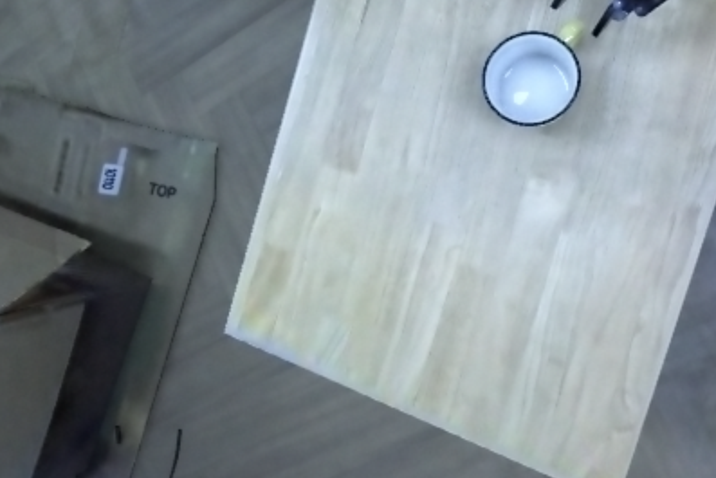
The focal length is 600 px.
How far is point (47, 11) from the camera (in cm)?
180.2
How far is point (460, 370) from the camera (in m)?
0.705
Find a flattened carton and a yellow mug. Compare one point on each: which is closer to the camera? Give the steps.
Flattened carton: at (62, 150), depth: about 176.0 cm
Yellow mug: at (511, 78), depth: about 68.4 cm
Compare the depths: 68.4 < 176.0
Answer: yellow mug
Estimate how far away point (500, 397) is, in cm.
69.0
